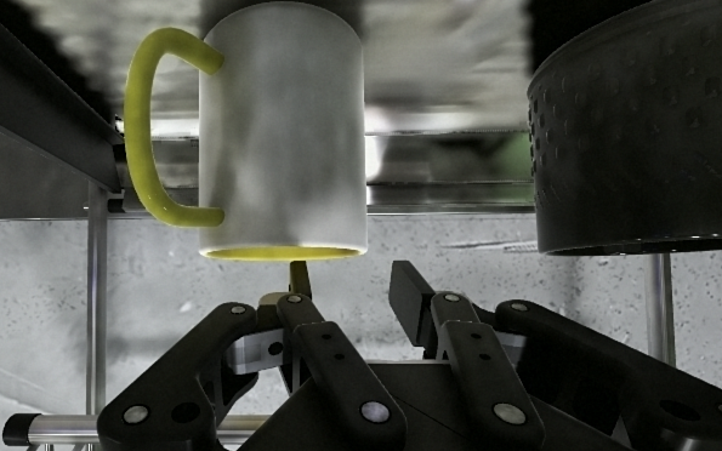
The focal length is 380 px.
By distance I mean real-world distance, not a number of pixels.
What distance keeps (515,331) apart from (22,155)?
44.4cm

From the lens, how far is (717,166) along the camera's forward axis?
185 mm

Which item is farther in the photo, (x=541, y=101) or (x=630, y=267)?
(x=630, y=267)

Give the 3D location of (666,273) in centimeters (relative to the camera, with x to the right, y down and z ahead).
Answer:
(22.3, 4.2, 35.5)

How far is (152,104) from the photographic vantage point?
0.228m

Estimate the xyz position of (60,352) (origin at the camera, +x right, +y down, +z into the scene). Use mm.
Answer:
(-302, 127, 305)

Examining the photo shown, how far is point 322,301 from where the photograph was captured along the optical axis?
0.377 metres

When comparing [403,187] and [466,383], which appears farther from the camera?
[403,187]

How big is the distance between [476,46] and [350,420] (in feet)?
0.662

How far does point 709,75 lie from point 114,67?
0.863ft

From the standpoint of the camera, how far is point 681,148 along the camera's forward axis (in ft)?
0.619

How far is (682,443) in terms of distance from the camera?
86 millimetres

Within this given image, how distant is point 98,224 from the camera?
271 millimetres

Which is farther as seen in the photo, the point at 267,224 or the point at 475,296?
the point at 475,296

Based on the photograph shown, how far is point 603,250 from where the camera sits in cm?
27.1

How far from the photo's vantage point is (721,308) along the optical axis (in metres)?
0.476

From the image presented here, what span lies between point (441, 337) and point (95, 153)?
10.51 inches
